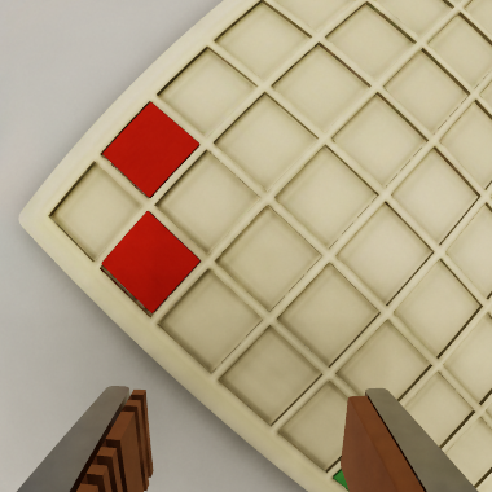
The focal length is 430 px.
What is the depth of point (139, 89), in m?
0.138
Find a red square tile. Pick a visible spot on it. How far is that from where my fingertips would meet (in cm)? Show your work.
Where the fingertips would meet: at (247, 433), depth: about 6.9 cm
Red square tile: at (148, 167), depth: about 13.9 cm
Forward = object depth - fingertip depth = 13.9 - 6.9 = 7.0 cm
Right of the fingertips: about -3.5 cm
Down from the fingertips: about -6.6 cm
Distance = sqrt(forward^2 + right^2 + down^2) = sqrt(7.0^2 + (-3.5)^2 + (-6.6)^2) = 10.2 cm
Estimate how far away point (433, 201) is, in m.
0.143
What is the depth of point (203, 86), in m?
0.141
